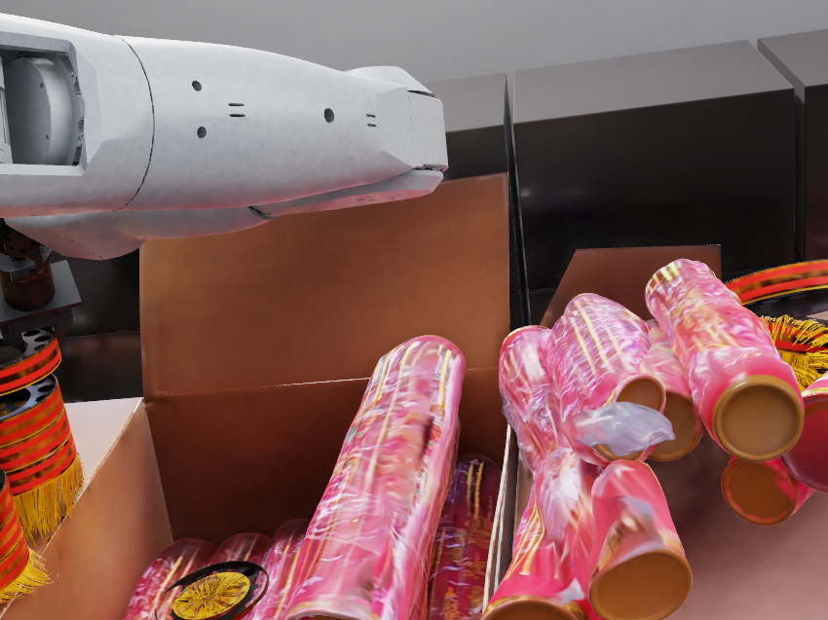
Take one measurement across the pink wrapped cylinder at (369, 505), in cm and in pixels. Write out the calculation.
Physical size: about 12.4 cm
Endpoints: (324, 492), (435, 525)
Apparent size = sqrt((435 - 324)^2 + (525 - 492)^2) = 116 px
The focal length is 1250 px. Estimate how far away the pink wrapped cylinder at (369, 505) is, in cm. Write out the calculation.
Depth = focal length * physical size / apparent size = 1250 * 12.4 / 116 = 133.6 cm
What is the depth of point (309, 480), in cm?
183.7
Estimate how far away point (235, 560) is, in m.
1.766
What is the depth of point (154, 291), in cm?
186.9
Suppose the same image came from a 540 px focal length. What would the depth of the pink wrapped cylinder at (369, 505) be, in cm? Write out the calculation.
Depth = focal length * physical size / apparent size = 540 * 12.4 / 116 = 57.7 cm
